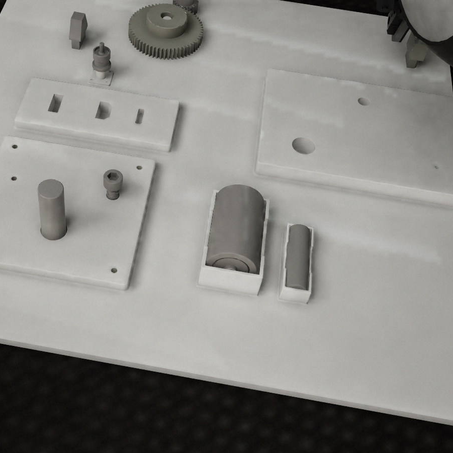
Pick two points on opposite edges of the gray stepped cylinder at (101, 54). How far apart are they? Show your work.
True size ~ 2.3 cm
Opposite edges: (101, 42), (101, 72)
Size in the image = 72 - 42 = 30 px
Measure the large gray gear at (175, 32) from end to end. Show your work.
True size ~ 6.2 cm
Opposite edges: (128, 27), (202, 36)
Size in the image = sqrt((202 - 128)**2 + (36 - 27)**2) = 75 px
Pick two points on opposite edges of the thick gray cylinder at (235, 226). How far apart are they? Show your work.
True size ~ 3.2 cm
Opposite edges: (211, 223), (261, 231)
Size in the image = sqrt((261 - 211)**2 + (231 - 223)**2) = 51 px
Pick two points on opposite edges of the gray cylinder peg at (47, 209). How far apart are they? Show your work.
True size ~ 1.6 cm
Opposite edges: (39, 210), (64, 208)
Size in the image = sqrt((64 - 39)**2 + (210 - 208)**2) = 25 px
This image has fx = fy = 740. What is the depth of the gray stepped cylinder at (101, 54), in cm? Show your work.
Depth = focal length * true size / size in the image = 740 * 2.3 / 30 = 56.7 cm
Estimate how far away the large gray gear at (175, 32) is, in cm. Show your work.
Depth = focal length * true size / size in the image = 740 * 6.2 / 75 = 61.2 cm
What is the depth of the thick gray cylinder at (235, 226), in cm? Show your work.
Depth = focal length * true size / size in the image = 740 * 3.2 / 51 = 46.4 cm
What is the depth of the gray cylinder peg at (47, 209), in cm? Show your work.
Depth = focal length * true size / size in the image = 740 * 1.6 / 25 = 47.4 cm
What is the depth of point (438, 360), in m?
0.451
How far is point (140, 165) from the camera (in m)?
0.523
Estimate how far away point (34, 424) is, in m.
0.419
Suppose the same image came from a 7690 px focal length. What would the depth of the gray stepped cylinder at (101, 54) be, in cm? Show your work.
Depth = focal length * true size / size in the image = 7690 * 2.3 / 30 = 589.6 cm
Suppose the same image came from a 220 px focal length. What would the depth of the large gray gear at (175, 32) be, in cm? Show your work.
Depth = focal length * true size / size in the image = 220 * 6.2 / 75 = 18.2 cm
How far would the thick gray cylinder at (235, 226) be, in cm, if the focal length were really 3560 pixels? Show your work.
Depth = focal length * true size / size in the image = 3560 * 3.2 / 51 = 223.4 cm
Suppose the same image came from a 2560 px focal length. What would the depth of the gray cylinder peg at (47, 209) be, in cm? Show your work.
Depth = focal length * true size / size in the image = 2560 * 1.6 / 25 = 163.8 cm
